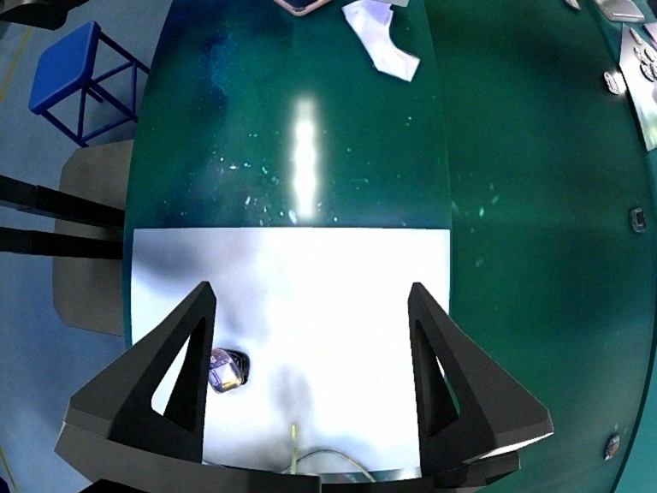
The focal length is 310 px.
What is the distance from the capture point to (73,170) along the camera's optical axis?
0.80 meters

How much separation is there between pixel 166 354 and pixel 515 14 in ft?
1.88

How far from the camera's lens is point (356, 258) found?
294 mm

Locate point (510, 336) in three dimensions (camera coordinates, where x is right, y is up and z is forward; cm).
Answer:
(20.1, -10.0, 29.5)

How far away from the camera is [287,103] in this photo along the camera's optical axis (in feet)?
1.01

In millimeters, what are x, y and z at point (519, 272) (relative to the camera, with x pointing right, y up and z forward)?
(211, -29, 300)

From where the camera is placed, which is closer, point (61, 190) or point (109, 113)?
point (61, 190)

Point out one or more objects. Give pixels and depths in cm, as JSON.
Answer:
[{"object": "stool", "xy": [62, 62], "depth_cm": 60.9}, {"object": "white tissue", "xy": [387, 56], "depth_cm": 30.7}]

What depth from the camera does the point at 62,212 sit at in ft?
1.72

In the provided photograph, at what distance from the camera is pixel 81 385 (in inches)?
38.61

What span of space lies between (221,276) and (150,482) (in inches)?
9.95

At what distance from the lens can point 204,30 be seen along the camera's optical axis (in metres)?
0.32

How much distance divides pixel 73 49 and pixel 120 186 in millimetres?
506

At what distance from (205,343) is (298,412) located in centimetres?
21.0

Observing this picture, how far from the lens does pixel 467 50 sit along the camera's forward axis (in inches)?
12.53

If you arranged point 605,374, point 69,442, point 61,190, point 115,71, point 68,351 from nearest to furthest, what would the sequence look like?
point 69,442 < point 605,374 < point 61,190 < point 115,71 < point 68,351

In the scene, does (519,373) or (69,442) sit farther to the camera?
(519,373)

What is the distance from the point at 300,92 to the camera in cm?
30.8
